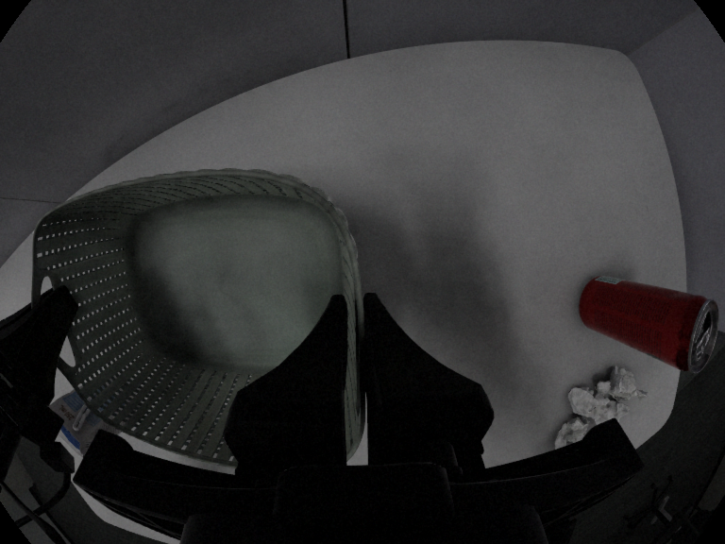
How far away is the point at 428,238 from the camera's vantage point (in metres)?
0.243

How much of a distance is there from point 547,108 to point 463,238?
0.172 m

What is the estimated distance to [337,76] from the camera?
0.750 ft

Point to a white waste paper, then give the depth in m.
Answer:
[619, 378], 0.218 m

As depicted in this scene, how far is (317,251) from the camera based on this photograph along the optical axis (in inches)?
7.50

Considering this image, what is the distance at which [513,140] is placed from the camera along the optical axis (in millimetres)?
232

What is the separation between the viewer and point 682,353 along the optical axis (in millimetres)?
108

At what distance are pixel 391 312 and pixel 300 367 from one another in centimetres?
18.7

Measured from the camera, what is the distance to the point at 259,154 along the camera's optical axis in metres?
0.237

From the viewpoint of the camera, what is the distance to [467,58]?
8.82 inches

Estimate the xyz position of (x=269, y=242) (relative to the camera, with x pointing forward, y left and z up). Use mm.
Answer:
(188, 61, 20)

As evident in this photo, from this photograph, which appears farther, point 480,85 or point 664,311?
point 480,85

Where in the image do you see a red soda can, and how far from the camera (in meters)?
(606, 311), 0.197 meters

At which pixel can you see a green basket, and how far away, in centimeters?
[211, 308], 20.1 centimeters

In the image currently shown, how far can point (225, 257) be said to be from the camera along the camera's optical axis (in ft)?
0.624

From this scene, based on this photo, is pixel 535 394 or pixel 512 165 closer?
pixel 512 165

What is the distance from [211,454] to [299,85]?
0.296m

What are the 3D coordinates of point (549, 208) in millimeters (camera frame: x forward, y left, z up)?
(238, -178, 61)

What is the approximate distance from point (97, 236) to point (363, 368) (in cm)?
21.3

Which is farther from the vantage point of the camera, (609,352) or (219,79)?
(609,352)
